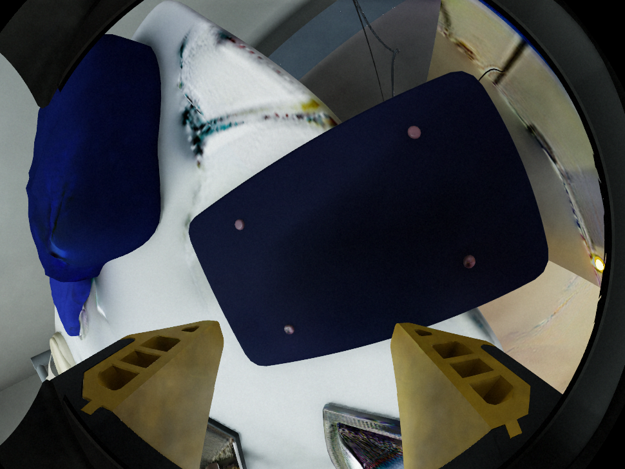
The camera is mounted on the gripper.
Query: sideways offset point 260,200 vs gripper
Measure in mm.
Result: Something like 28mm to the left.
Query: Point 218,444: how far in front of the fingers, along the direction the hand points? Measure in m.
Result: Around 0.011m to go.
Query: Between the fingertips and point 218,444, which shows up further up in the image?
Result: In the image, the fingertips appear further up.
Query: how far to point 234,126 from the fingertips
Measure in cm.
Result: It measures 13.2cm.
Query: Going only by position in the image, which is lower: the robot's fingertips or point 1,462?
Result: In the image, point 1,462 appears lower than the robot's fingertips.
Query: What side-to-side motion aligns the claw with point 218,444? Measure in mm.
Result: About 86mm to the left.
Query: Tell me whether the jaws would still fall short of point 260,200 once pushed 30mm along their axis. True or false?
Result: true
